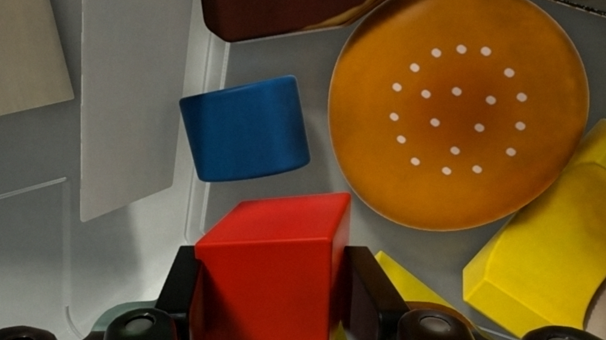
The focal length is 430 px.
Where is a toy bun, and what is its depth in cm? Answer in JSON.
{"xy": [423, 146], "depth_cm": 12.2}
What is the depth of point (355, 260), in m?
0.11
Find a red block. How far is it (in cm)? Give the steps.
Position in the image: (287, 318)
Edge pixels: (203, 273), (341, 280)
Size in the image = sqrt((341 - 203)^2 + (280 - 273)^2) = 138 px
Real size: about 3.4 cm
Distance = focal length * real size / size in the image = 430 * 3.4 / 138 = 10.6 cm
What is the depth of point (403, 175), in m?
0.13
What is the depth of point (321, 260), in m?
0.09
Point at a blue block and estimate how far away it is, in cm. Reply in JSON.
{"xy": [255, 115], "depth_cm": 12.9}
